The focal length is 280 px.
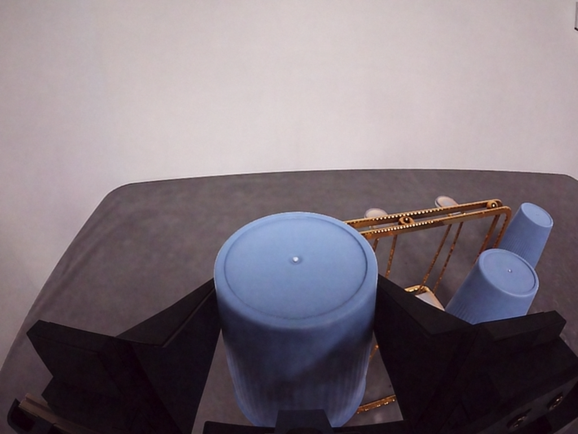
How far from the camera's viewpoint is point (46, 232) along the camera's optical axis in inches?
26.76

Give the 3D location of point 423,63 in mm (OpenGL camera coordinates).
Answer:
(276, 315, -474)

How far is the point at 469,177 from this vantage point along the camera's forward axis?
1.904 ft

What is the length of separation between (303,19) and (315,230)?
0.484 meters

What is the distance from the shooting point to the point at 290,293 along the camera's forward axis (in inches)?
3.32

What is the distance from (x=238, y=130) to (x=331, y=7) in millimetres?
308

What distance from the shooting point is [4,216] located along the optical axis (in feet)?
2.063

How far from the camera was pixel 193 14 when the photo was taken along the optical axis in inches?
16.00

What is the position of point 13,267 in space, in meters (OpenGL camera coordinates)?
(-1.096, -0.199, -0.730)

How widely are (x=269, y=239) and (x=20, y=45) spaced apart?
2.593 ft

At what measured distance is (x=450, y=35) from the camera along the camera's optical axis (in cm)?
43.4

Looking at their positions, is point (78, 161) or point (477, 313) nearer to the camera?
point (477, 313)

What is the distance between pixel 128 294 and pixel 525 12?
38.64 inches

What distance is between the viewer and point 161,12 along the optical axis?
39.4cm

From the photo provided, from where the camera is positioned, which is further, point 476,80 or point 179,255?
point 476,80

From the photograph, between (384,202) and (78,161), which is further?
(78,161)

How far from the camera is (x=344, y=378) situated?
0.314 feet
